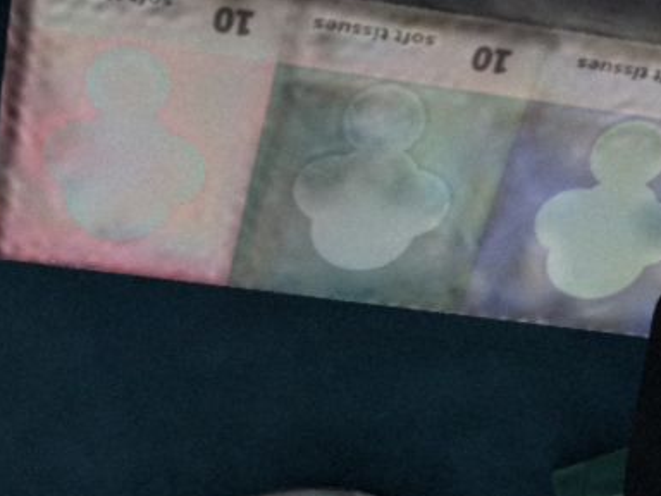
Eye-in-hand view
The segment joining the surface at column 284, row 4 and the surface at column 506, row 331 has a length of 13.3 centimeters.
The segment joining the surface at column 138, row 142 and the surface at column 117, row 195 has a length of 1.5 centimeters.
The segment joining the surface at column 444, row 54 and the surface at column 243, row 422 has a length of 14.0 centimeters.
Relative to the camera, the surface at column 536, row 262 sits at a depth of 36.0 centimeters.
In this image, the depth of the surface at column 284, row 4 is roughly 31.5 centimeters.
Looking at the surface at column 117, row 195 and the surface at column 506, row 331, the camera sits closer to the surface at column 117, row 195.
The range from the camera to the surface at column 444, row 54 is 32.5 centimeters.
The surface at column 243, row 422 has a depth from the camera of 42.2 centimeters.
